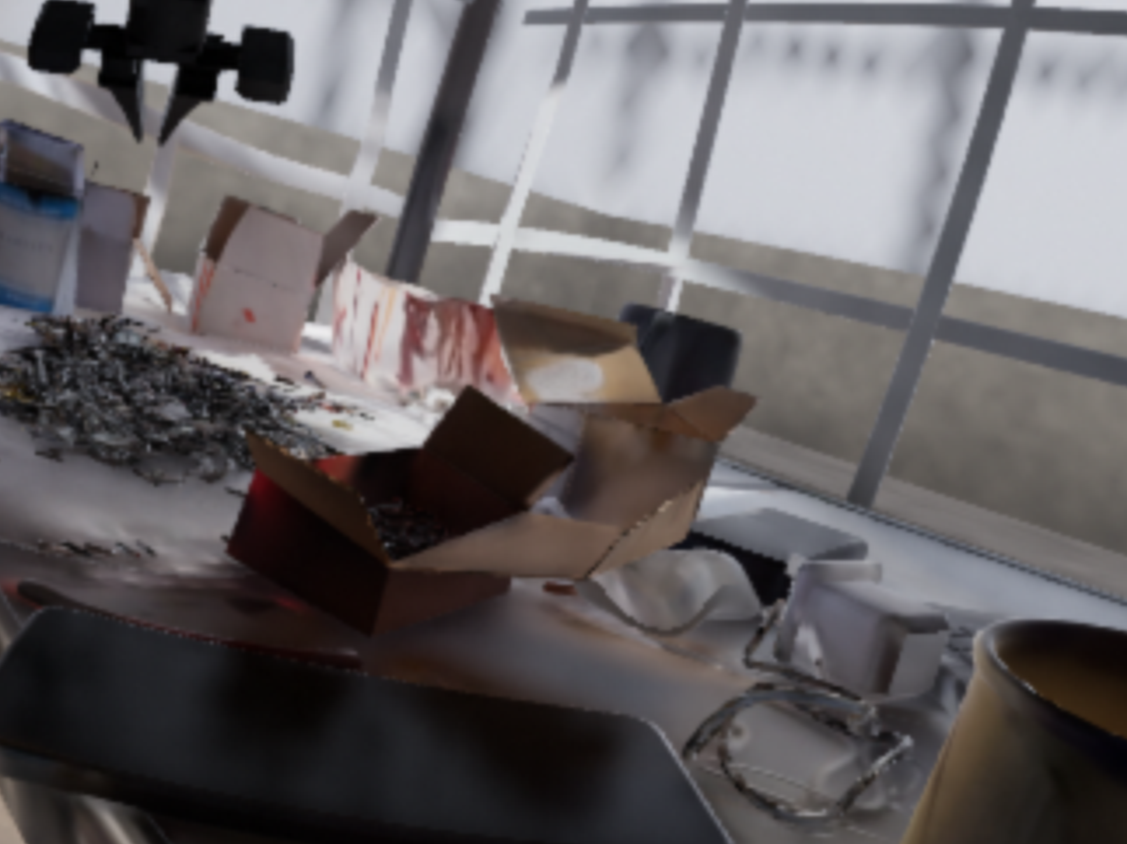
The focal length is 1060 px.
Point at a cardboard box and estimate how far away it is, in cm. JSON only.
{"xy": [250, 295], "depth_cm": 78.3}
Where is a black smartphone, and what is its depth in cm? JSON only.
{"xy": [159, 716], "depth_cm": 19.8}
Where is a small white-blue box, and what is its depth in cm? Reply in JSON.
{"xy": [19, 169], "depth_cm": 67.0}
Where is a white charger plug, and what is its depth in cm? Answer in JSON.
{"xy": [838, 628], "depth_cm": 34.6}
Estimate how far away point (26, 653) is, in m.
0.20
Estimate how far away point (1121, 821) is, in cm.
11.8
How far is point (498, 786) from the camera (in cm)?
21.0
